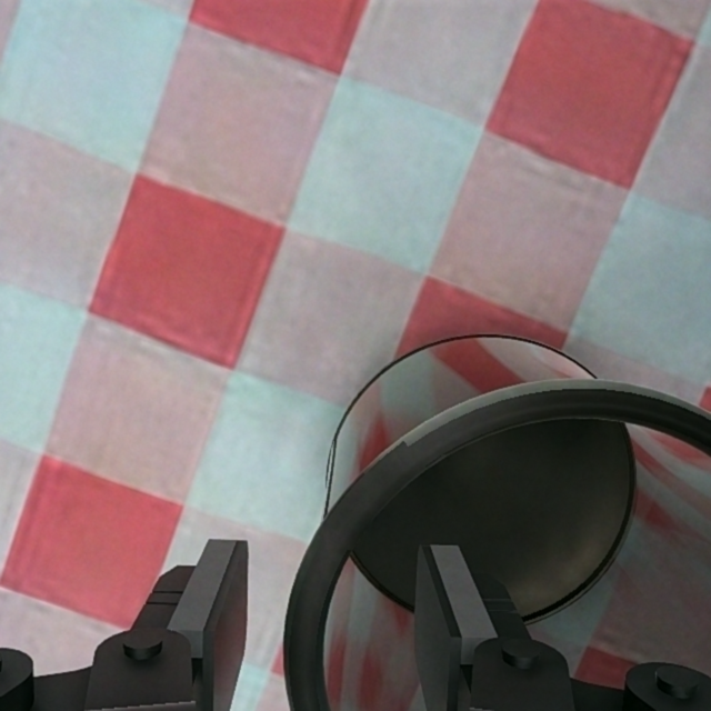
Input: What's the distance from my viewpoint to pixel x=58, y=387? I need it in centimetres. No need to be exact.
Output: 22 centimetres
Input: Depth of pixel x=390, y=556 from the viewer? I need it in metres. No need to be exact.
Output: 0.23 metres
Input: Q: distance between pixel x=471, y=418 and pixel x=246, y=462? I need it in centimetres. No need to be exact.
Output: 11 centimetres
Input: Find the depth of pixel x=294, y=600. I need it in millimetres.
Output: 130 millimetres
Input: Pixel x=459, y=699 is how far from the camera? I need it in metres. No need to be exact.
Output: 0.11 metres
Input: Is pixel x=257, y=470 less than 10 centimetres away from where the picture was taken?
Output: no
